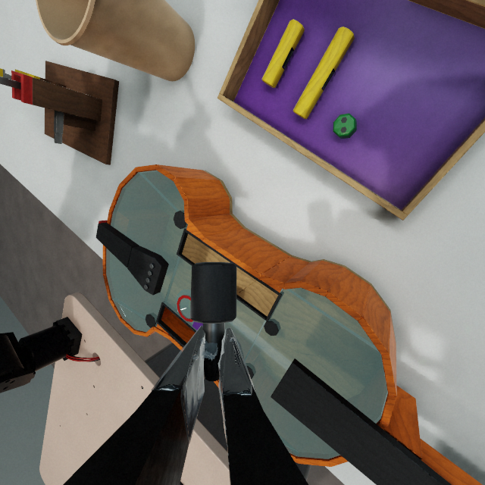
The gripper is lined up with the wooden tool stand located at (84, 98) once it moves 0.164 m left and 0.100 m up.
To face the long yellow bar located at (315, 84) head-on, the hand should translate 0.060 m right and 0.100 m up.
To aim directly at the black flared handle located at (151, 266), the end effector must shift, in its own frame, down.
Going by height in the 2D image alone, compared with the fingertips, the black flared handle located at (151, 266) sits higher.
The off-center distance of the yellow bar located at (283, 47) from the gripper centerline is 0.039 m right.
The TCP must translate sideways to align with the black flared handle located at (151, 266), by 0.061 m left.
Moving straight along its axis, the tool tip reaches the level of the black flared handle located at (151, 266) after 0.098 m.
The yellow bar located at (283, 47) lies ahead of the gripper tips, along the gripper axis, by 0.142 m.
